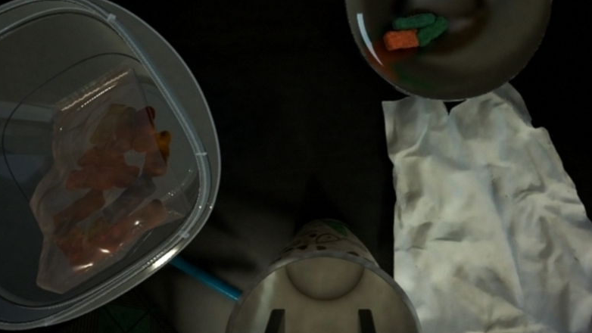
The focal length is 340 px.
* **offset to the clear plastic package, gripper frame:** 13.2 centimeters left / 6.9 centimeters up / 1.6 centimeters forward
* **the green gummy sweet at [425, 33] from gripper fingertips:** 20.5 centimeters
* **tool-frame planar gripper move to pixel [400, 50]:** 5.8 centimeters right / 16.3 centimeters up
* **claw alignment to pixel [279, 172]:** 3.5 centimeters left / 6.9 centimeters up
